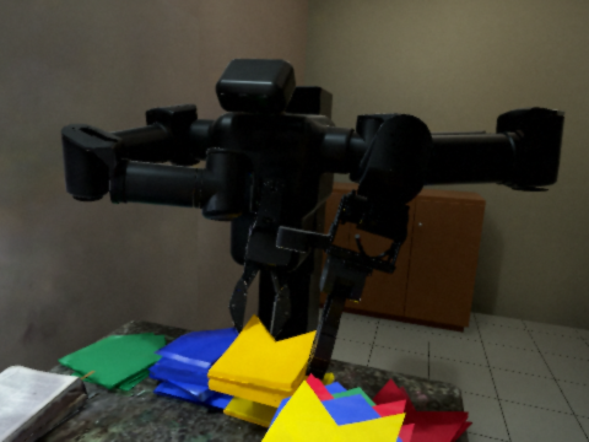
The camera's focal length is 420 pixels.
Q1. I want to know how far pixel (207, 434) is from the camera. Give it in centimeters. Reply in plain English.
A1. The estimated depth of pixel (207, 434) from the camera is 63.3 cm.

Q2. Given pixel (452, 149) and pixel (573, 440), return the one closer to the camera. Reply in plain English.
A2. Between pixel (452, 149) and pixel (573, 440), the one more in the foreground is pixel (452, 149).

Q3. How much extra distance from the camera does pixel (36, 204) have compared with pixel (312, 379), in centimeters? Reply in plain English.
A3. Along the optical axis, pixel (36, 204) lies beyond pixel (312, 379) by 46.5 cm.

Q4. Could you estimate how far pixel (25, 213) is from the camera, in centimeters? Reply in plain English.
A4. The distance from the camera to pixel (25, 213) is 102.1 cm.

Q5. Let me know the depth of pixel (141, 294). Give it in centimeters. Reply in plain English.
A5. From the lens, pixel (141, 294) is about 151.3 cm away.

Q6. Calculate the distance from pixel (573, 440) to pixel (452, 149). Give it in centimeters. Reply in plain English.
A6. Measured point to point, pixel (573, 440) and pixel (452, 149) are 184.5 cm apart.

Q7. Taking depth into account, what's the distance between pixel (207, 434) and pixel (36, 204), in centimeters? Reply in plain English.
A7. The distance separating pixel (207, 434) and pixel (36, 204) is roughly 76.2 cm.

